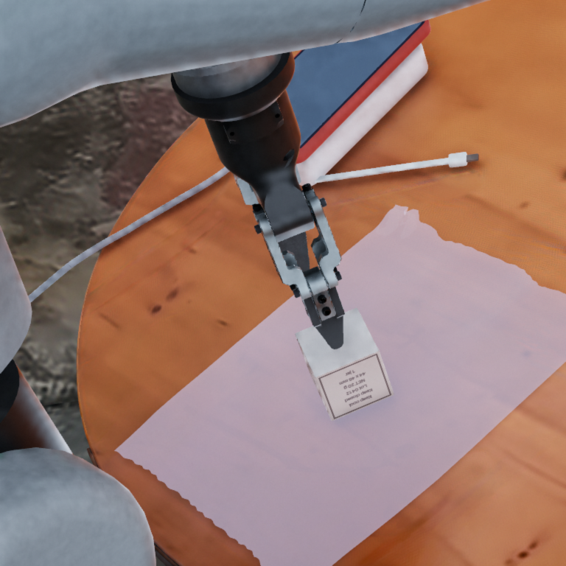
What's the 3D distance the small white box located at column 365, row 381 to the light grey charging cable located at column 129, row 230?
Roughly 0.28 m.
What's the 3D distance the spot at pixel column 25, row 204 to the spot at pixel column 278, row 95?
Roughly 0.97 m.
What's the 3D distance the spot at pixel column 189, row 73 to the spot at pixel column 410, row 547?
Roughly 0.31 m.
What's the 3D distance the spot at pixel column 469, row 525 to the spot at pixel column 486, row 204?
Roughly 0.28 m.
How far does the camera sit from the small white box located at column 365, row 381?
The small white box located at column 365, row 381 sits about 1.23 m away.
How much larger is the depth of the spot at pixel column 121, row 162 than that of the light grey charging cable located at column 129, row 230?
0.53 m behind.
